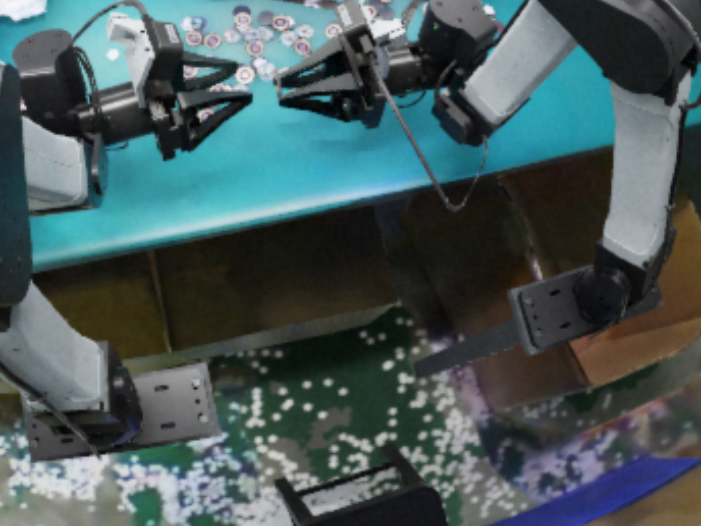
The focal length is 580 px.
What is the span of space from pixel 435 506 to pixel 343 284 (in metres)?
0.448

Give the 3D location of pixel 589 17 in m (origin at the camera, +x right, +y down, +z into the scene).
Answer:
(0.177, -0.167, 0.367)

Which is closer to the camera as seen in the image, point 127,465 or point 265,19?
point 265,19

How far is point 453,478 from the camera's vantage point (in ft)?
4.581

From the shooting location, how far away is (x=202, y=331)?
105.9 centimetres

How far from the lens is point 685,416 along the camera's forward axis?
1519mm

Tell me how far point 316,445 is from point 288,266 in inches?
20.12

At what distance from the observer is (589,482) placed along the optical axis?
144.0cm

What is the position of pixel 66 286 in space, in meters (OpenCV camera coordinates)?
(-0.537, 0.054, 1.015)

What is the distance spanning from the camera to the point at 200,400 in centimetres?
57.2

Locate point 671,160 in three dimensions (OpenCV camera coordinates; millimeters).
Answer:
(274, -77, 438)

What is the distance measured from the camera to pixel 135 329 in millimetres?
1018

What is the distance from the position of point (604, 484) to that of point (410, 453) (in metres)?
0.539

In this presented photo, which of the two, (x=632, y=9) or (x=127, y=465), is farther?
(x=127, y=465)

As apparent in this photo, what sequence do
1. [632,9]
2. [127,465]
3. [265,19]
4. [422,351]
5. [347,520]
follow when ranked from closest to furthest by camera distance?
[632,9], [265,19], [347,520], [127,465], [422,351]

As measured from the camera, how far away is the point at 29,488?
1232 mm

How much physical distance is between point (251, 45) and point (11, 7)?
0.367 meters

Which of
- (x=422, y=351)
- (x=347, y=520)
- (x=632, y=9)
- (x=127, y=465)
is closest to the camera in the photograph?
(x=632, y=9)

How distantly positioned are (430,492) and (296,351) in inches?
22.45

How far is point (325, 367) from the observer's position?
1415mm

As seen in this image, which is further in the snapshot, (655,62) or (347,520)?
(347,520)

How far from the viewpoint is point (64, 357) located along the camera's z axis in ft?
1.178

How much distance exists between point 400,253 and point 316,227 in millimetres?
424
